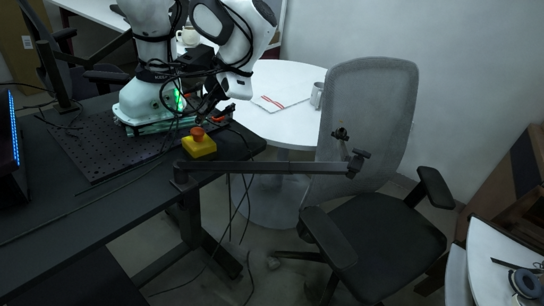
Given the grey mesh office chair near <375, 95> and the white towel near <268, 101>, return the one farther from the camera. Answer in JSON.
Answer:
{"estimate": "white towel"}
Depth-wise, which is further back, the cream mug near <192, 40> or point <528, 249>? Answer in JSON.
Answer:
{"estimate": "cream mug near <192, 40>"}
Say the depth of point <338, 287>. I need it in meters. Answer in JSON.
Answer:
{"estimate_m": 1.44}
